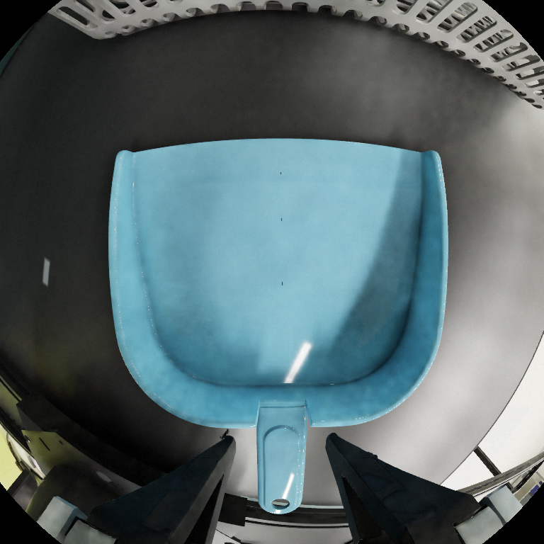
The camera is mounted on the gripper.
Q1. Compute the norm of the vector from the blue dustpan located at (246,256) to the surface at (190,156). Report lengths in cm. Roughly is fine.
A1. approx 6 cm

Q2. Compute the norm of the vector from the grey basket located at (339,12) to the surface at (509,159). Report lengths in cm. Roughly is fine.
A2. approx 15 cm

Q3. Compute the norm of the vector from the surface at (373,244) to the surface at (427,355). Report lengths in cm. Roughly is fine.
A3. approx 6 cm

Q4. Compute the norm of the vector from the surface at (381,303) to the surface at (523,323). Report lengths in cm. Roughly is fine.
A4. approx 16 cm

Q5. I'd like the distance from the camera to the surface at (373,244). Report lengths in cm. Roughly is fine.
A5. That's 10 cm.

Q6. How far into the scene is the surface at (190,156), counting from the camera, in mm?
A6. 98 mm.

